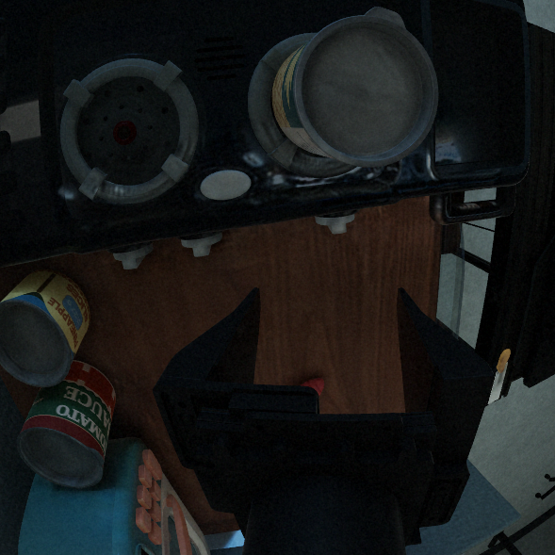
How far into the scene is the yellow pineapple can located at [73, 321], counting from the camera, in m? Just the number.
0.222

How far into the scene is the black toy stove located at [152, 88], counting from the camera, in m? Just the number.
0.172

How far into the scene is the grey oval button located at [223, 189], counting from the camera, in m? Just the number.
0.199

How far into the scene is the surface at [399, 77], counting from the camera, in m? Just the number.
0.139

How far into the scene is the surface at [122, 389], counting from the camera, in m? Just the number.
0.288

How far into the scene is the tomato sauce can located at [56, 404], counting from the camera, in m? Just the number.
0.217

